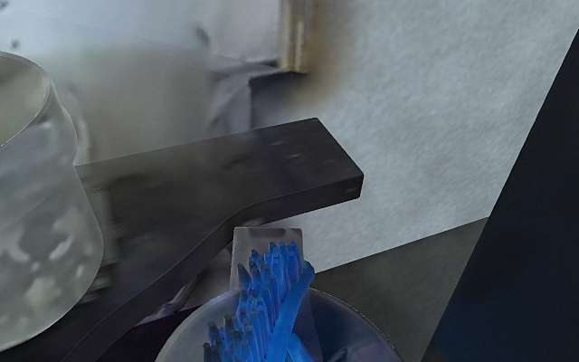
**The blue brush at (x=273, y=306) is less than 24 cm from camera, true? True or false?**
true

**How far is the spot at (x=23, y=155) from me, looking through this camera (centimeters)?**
approx. 13.0 cm

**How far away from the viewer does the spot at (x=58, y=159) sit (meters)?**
approx. 0.144 m

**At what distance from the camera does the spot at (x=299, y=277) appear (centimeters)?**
approx. 12.9 cm

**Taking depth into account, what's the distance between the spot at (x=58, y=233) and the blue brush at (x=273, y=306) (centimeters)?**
approx. 9.0 cm

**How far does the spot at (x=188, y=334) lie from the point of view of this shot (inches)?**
approx. 6.8 in

